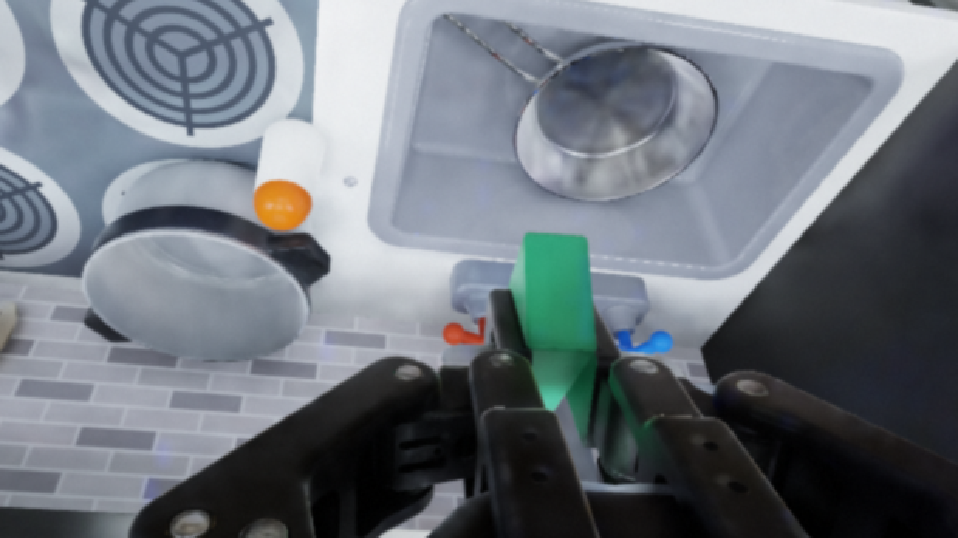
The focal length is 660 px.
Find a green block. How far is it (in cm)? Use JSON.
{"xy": [536, 283], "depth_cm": 14.4}
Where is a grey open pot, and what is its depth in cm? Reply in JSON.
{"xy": [195, 249], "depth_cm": 42.4}
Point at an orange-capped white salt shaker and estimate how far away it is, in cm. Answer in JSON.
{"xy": [290, 200], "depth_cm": 31.5}
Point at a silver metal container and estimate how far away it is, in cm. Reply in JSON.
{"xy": [576, 143], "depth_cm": 45.2}
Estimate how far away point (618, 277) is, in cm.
44.5
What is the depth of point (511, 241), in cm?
42.3
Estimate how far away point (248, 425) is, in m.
0.415
